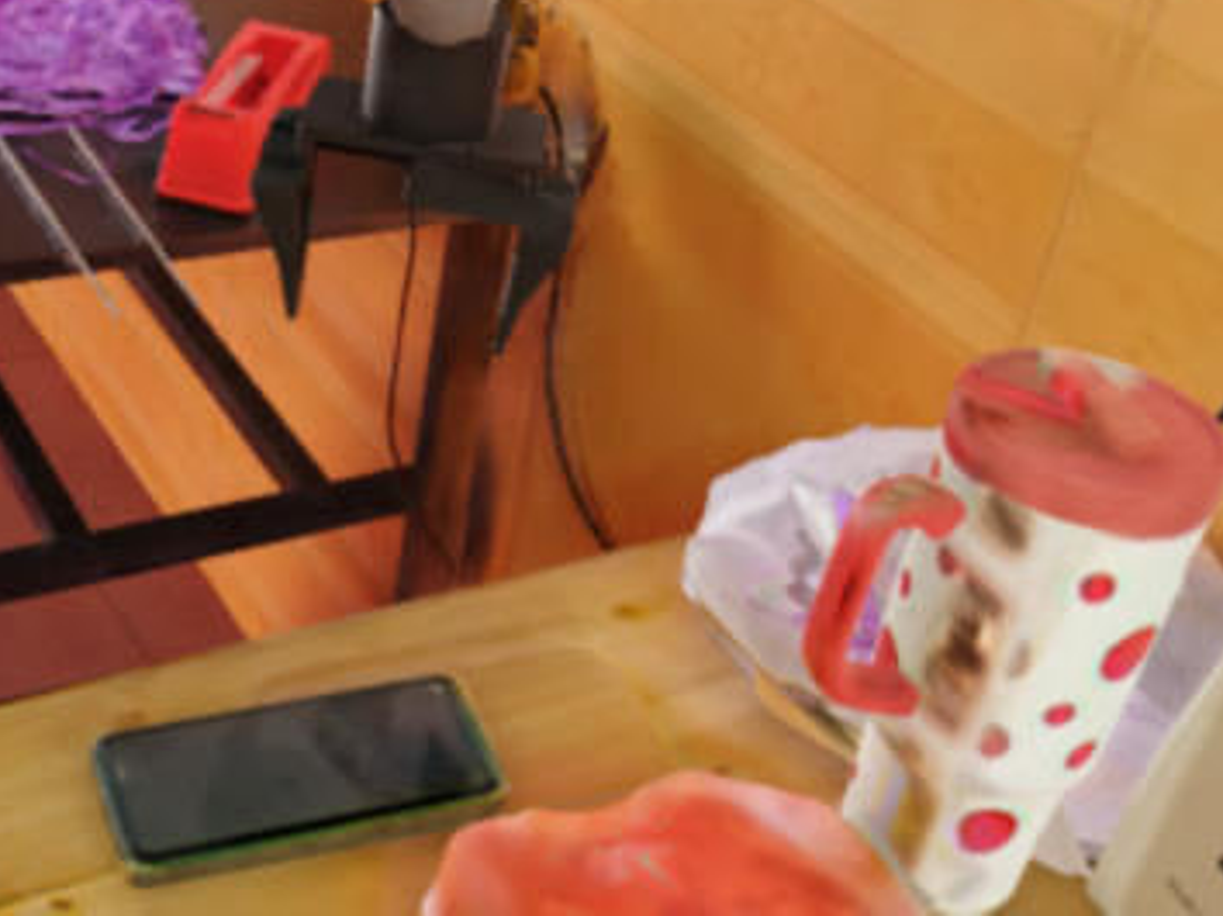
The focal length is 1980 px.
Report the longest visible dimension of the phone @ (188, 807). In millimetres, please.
approximately 170mm
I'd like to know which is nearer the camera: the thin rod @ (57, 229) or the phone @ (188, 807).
the phone
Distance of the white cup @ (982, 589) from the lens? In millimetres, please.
approximately 725mm
